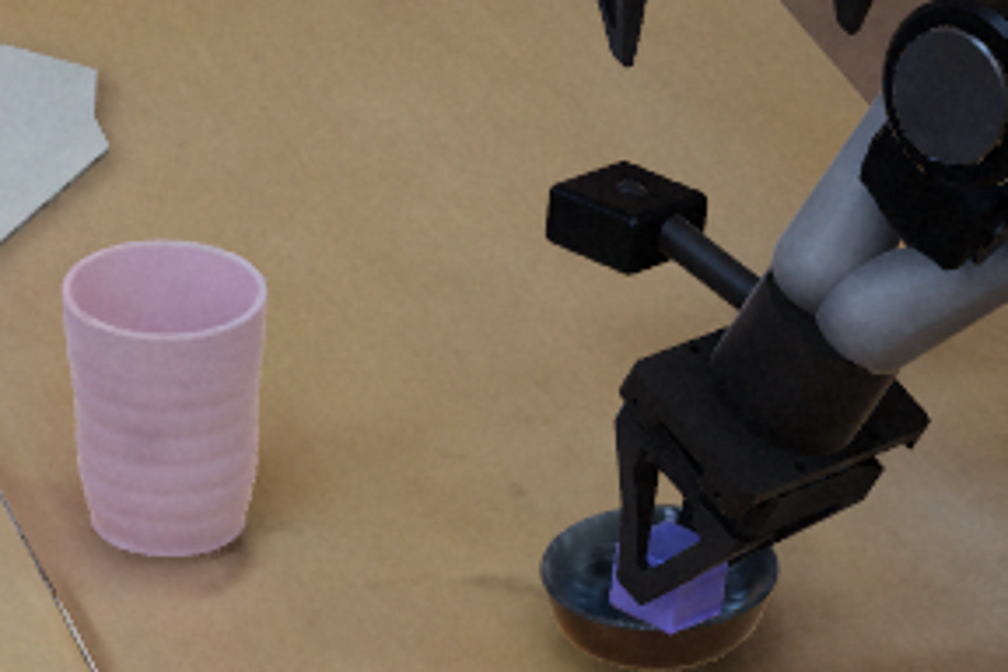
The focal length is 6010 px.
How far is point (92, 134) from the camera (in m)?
2.596
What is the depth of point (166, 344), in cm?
223.7
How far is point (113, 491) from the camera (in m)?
2.283
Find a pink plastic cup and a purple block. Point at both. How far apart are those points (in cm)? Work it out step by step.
Pink plastic cup: pixel (155, 407), depth: about 225.4 cm
Purple block: pixel (698, 600), depth: about 213.2 cm
Offset across the image: about 20.4 cm
Depth offset = 225.4 - 213.2 = 12.2 cm
Straight-line distance = sqrt(offset across the image^2 + depth offset^2) = sqrt(20.4^2 + 12.2^2) = 23.8 cm
